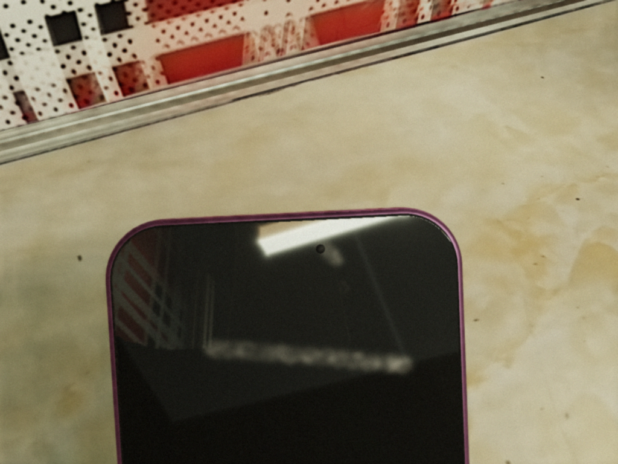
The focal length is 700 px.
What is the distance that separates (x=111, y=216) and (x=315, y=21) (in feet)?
0.765

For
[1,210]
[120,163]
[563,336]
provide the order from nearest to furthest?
[563,336], [1,210], [120,163]

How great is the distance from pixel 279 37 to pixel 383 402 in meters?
0.411

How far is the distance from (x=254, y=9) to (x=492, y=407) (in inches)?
12.59

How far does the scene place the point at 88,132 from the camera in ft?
1.440

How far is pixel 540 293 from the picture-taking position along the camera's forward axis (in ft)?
1.094

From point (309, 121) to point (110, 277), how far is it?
296 mm

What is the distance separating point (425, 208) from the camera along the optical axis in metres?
0.371

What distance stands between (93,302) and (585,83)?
327 mm

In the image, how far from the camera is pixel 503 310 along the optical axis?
0.327 m

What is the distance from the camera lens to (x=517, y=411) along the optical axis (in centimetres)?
29.3

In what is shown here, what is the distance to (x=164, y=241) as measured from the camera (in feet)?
0.450

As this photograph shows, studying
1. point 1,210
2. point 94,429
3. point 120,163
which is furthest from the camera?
point 120,163

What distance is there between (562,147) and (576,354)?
0.465 feet

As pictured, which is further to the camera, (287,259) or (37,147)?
(37,147)

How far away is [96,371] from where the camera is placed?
306 millimetres

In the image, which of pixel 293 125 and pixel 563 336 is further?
pixel 293 125

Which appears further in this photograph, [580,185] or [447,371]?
[580,185]

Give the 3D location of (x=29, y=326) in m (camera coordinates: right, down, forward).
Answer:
(-0.129, 0.044, 0.323)

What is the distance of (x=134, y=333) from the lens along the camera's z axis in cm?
13.8

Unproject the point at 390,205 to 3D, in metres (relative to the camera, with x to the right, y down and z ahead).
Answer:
(0.044, -0.014, 0.373)

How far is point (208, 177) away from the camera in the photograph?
38.8cm

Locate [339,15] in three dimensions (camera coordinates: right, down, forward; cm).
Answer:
(2.3, -16.1, 51.9)
